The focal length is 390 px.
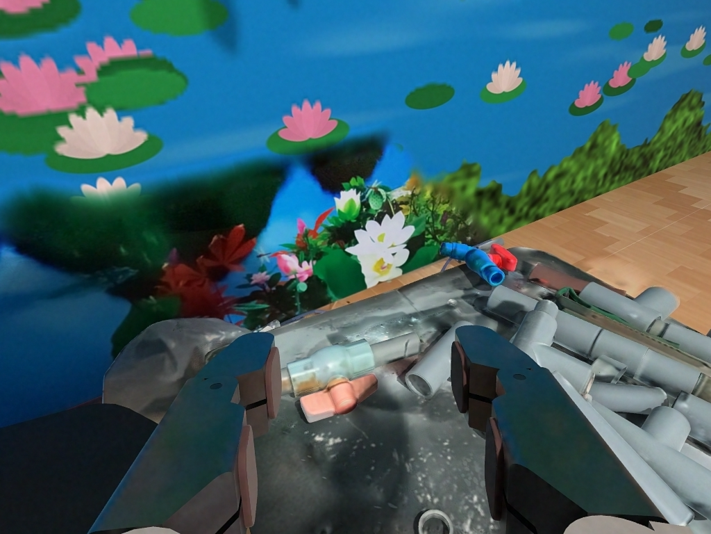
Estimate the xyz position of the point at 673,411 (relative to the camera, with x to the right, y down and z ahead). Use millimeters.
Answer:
(221, 101, 270)

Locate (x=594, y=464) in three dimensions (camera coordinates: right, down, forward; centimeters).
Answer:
(6.7, 5.6, 11.0)

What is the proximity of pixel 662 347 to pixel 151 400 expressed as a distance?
0.639 metres

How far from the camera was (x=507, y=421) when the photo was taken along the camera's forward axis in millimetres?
130

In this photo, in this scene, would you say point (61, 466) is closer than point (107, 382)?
Yes

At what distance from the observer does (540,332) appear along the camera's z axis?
1.011 feet

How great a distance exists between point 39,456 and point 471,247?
1.552 ft

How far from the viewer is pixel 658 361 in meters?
0.303

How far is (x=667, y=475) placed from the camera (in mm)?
240

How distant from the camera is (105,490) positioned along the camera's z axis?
0.306 metres

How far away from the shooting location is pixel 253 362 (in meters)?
0.182

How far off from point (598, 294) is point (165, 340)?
0.553 m

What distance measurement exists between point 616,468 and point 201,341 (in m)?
0.584

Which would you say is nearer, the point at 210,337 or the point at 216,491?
the point at 216,491

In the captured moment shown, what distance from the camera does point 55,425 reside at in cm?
35.9

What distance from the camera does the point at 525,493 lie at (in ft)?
0.365
